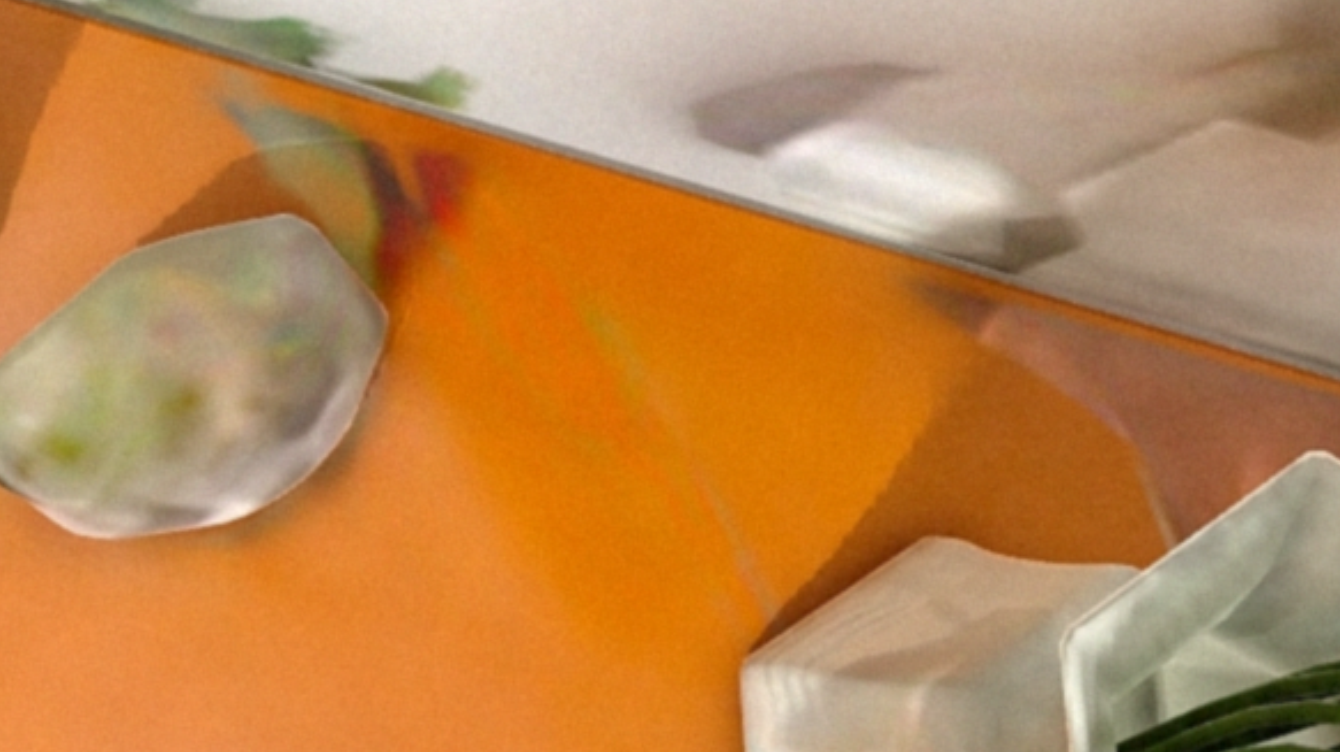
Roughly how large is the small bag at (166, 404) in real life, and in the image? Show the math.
Real size ≈ 7.9 cm
Edges: (41, 510), (342, 258)
Size in pixels = √((342 − 41)² + (510 − 258)²) = 393 px
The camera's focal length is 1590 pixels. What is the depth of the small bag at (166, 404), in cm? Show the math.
Distance from the camera = focal length × real size / size in pixels = 1590 × 7.9 / 393 = 32.0 cm
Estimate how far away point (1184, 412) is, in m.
0.43
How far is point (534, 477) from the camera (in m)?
0.38
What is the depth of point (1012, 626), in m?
0.31
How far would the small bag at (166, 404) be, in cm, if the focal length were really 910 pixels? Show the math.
Distance from the camera = focal length × real size / size in pixels = 910 × 7.9 / 393 = 18.3 cm
